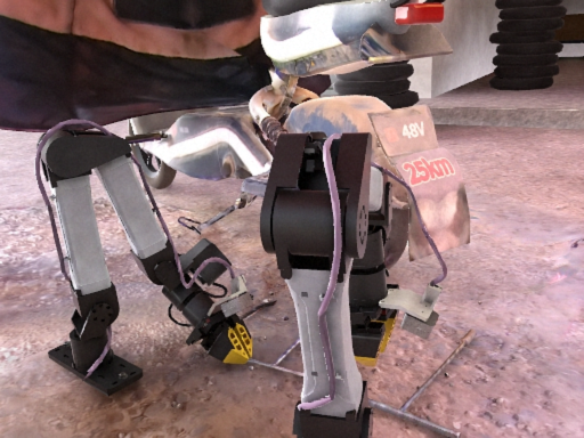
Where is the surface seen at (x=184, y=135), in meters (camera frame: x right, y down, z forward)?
(-0.304, -0.236, 1.639)

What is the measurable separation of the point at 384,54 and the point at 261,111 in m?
0.397

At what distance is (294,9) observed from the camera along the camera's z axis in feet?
3.943

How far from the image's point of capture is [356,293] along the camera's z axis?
2.649 ft

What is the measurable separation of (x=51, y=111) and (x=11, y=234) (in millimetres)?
450

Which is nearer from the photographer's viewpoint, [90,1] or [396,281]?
[396,281]

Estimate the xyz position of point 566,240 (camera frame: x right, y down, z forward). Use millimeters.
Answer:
(724, 56, 1535)

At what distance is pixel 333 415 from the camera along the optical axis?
638 mm

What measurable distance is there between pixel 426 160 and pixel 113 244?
929 millimetres

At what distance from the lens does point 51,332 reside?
113.0 centimetres

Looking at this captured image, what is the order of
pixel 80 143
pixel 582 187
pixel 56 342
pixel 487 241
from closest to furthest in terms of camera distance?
pixel 80 143
pixel 56 342
pixel 487 241
pixel 582 187

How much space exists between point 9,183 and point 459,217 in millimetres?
2153

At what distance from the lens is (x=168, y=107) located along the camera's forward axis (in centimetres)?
161.9

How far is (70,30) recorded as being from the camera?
1.586 meters

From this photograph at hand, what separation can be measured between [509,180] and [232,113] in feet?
3.731

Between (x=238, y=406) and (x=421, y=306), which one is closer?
(x=421, y=306)

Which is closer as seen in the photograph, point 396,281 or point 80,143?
point 80,143

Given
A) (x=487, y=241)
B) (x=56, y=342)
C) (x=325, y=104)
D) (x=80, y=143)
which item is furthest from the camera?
(x=487, y=241)

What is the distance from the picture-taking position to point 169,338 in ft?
3.623

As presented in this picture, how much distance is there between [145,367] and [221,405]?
188 millimetres

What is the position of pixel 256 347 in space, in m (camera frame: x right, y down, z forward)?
(-0.066, 0.237, 1.075)

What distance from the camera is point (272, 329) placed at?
1.137 meters

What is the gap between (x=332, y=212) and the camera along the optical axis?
20.40 inches
